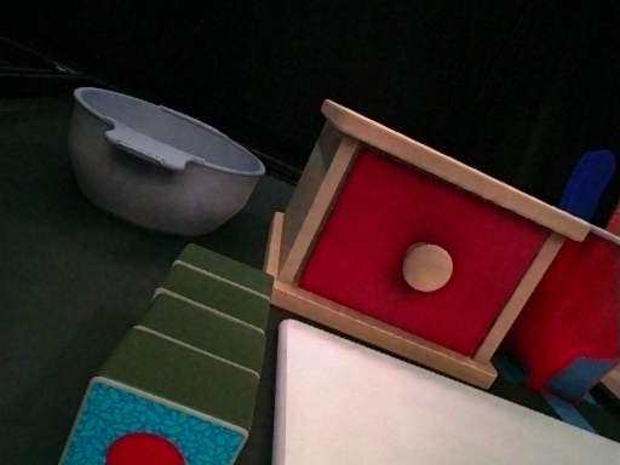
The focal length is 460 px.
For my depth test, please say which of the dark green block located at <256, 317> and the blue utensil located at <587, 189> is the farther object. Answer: I think the blue utensil.
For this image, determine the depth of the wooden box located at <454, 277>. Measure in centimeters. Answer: Maybe 25.6 cm.
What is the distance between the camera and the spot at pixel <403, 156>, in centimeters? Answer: Close to 22.7 cm.
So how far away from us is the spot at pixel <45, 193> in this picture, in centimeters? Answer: Depth: 25.5 cm.
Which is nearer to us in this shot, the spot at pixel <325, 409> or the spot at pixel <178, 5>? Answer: The spot at pixel <325, 409> is closer.
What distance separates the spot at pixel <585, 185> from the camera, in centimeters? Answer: It's about 33.3 cm away.
